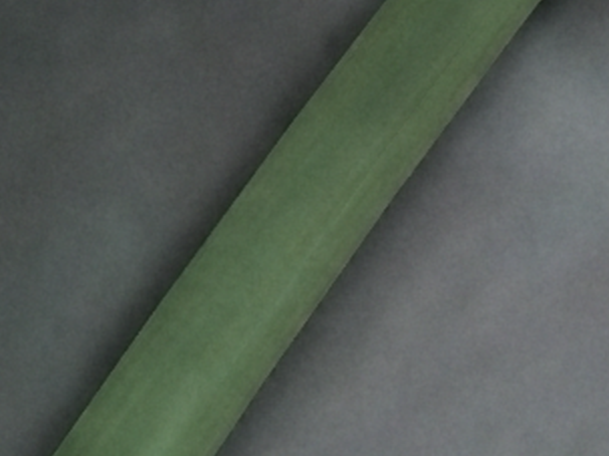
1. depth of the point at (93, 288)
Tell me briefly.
Seen from the camera, the point at (93, 288) lies at a depth of 44.4cm.
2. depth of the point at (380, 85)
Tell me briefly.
Seen from the camera, the point at (380, 85) lies at a depth of 44.2cm.
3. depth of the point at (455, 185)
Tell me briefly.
Seen from the camera, the point at (455, 185) lies at a depth of 45.3cm.
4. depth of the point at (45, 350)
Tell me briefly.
Seen from the camera, the point at (45, 350) lies at a depth of 43.8cm.
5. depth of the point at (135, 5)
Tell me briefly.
Seen from the camera, the point at (135, 5) lies at a depth of 46.9cm.
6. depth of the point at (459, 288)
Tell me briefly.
Seen from the camera, the point at (459, 288) lies at a depth of 44.4cm.
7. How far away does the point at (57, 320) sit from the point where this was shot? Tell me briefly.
The range from the camera to the point at (57, 320) is 44.1cm.
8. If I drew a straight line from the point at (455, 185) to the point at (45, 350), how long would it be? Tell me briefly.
The distance of the point at (455, 185) from the point at (45, 350) is about 5.6cm.
